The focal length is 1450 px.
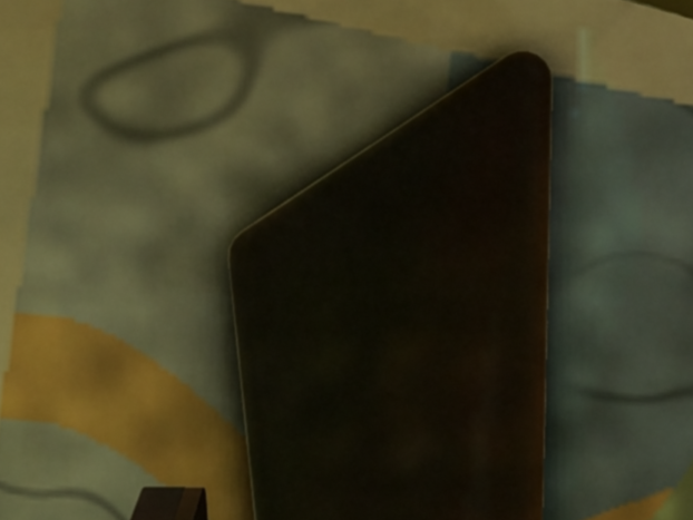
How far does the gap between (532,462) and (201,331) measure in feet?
0.19

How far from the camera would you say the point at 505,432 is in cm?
23.4

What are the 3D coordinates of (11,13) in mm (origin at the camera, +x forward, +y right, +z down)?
(242, -55, -40)

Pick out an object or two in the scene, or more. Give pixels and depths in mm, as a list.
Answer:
- small dark flat block [403,410]: 233 mm

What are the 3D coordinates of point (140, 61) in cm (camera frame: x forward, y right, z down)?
(24.3, -3.4, -3.3)

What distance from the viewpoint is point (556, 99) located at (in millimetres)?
244

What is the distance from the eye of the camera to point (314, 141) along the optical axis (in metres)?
0.24

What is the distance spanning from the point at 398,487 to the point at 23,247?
7.3 centimetres

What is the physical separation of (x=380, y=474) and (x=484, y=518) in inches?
0.73

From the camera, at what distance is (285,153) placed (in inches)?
9.58

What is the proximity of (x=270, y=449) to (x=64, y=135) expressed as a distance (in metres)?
0.06

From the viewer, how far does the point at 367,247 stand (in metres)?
0.23

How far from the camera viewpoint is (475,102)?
0.23m

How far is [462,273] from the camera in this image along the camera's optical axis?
0.768ft

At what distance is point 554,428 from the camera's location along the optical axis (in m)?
0.24
